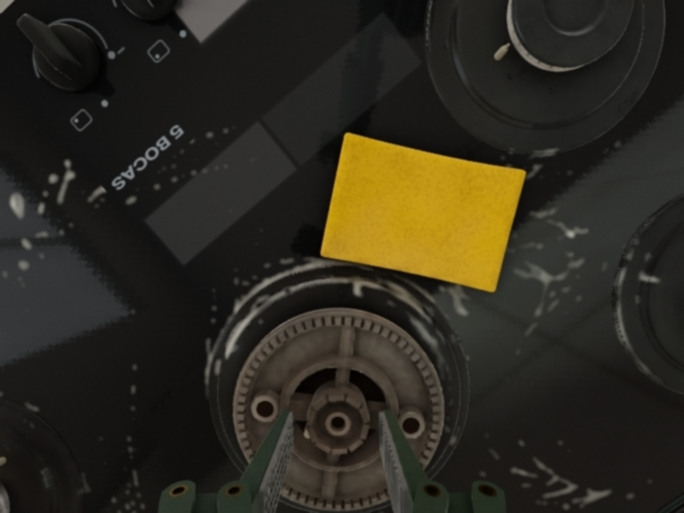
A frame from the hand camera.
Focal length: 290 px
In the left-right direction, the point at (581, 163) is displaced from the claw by seventeen centimetres right.
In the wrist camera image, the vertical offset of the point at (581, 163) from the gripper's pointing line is seventeen centimetres up.
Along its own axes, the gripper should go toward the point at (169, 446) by thirteen centimetres left and four centimetres down.
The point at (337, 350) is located five centimetres from the end effector's fingertips.
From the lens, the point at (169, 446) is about twenty-three centimetres away.
